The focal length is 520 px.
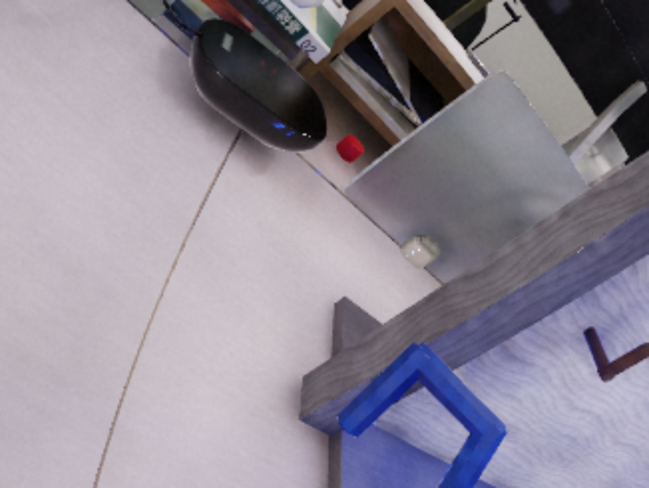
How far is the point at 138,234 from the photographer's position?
8.96 inches

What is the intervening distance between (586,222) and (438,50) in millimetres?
285

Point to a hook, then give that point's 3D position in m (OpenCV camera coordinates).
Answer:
(369, 411), at (0.007, 0.027, 0.080)

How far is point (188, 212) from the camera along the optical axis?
0.860 feet

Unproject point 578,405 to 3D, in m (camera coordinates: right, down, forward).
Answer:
(0.132, 0.086, 0.239)

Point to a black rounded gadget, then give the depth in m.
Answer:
[245,64], 0.329 m

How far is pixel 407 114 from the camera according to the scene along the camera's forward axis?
43.4cm

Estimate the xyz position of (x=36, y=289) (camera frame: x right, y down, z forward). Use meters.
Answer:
(-0.108, 0.015, 0.172)

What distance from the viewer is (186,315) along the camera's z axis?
0.728 ft

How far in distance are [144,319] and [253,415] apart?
62 millimetres

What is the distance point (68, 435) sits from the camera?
150mm

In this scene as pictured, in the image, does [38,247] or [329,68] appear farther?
[329,68]

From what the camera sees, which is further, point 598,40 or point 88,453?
point 598,40

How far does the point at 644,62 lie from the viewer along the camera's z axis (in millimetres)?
478

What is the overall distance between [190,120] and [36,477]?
0.746 feet

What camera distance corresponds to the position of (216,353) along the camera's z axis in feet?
0.727

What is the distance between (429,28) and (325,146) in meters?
0.133

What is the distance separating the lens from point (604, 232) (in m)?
0.156

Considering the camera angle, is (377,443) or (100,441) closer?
(100,441)
